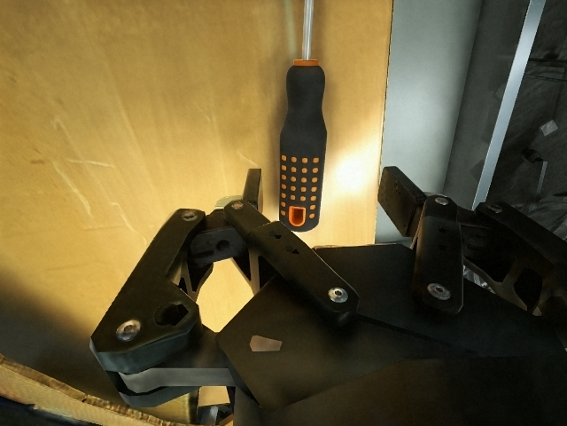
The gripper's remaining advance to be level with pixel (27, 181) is 1.2 in.
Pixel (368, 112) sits 7.0 in from the camera.
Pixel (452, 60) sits 12.8 in from the gripper's fingertips.
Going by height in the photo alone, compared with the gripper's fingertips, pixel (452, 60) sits higher.
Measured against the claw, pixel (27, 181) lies left.
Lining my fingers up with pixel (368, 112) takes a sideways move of 1.4 in right.
